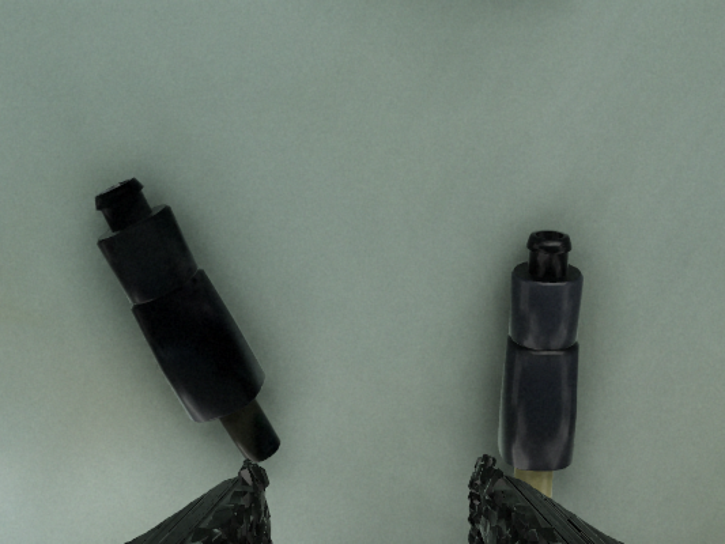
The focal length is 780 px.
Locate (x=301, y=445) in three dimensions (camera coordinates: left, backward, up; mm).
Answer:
(15, -191, -42)

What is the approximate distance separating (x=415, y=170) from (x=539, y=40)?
0.117ft

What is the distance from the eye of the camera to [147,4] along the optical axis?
154 mm

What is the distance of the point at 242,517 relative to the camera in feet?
0.302

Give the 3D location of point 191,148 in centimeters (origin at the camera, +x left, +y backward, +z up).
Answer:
(3.6, -16.5, 2.6)

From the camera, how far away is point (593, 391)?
0.184 meters

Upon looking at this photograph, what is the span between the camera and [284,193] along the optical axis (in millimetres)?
168

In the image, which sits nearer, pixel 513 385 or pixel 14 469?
pixel 513 385

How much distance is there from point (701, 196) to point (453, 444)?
8.0cm

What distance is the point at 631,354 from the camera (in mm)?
180

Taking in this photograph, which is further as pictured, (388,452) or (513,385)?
(388,452)

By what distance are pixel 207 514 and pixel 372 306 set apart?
0.093m

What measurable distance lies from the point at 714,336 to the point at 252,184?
0.359ft

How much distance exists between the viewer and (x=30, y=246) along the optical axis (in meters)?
0.174

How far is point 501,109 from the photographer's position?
0.526 ft

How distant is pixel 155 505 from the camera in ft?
0.653
